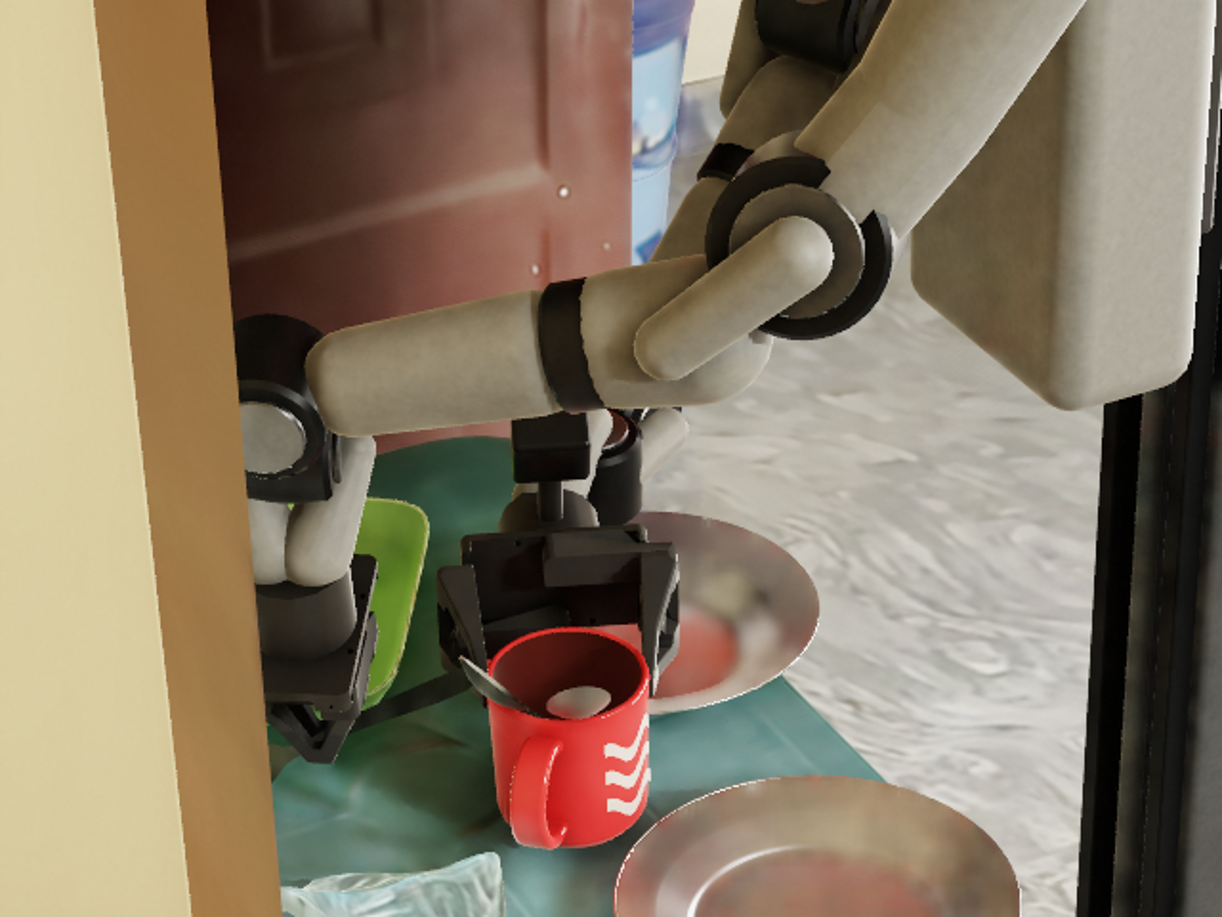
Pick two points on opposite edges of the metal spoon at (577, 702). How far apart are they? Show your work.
Real size ≈ 3.4 cm
Opposite edges: (546, 708), (610, 697)
Apparent size = √((610 − 546)² + (708 − 697)²) = 65 px
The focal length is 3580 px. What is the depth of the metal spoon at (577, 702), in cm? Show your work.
Depth = focal length × real size / apparent size = 3580 × 3.4 / 65 = 187.3 cm
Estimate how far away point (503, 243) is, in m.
2.664
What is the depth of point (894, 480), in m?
3.510
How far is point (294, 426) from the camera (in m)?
1.732
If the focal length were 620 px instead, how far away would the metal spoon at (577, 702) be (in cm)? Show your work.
Depth = focal length × real size / apparent size = 620 × 3.4 / 65 = 32.4 cm
